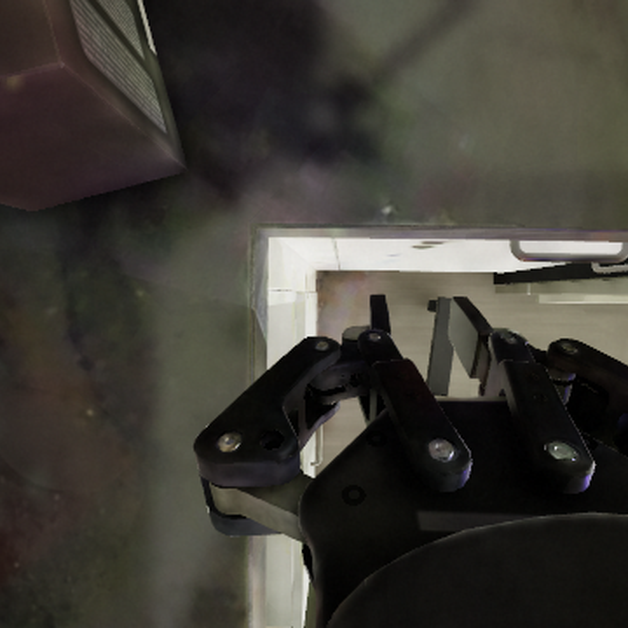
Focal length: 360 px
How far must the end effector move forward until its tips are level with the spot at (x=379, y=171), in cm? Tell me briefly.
Looks like 4.3 cm.
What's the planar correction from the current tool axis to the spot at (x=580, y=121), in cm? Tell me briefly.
Just 8.7 cm right and 8.3 cm up.
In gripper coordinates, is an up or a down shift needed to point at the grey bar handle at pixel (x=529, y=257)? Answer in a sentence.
You'd move down.
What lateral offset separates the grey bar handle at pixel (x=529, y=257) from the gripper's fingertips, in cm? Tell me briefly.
Best guess: 12.5 cm right.
